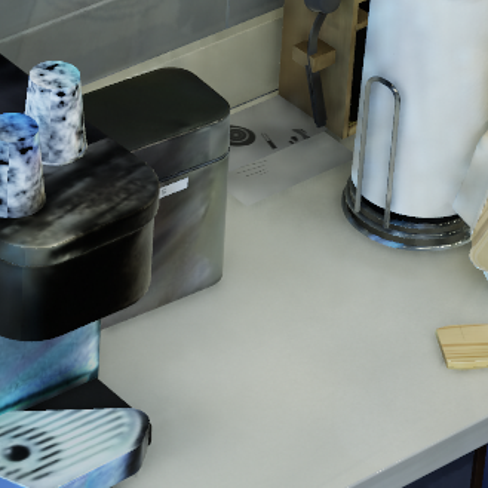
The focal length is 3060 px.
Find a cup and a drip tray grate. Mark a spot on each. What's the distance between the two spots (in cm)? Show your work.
Cup: pixel (61, 95), depth ≈ 287.6 cm
Drip tray grate: pixel (101, 439), depth ≈ 302.2 cm
Gap in the image plane ≈ 34.0 cm
Depth gap = 302.2 − 287.6 = 14.6 cm
Total distance = √(gap in the image plane² + depth gap²) = √(34.0² + 14.6²) = 37.0 cm
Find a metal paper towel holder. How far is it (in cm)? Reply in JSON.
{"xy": [427, 224], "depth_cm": 335.4}
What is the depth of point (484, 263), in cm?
331.9
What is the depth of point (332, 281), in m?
3.317
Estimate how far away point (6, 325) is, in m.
2.860
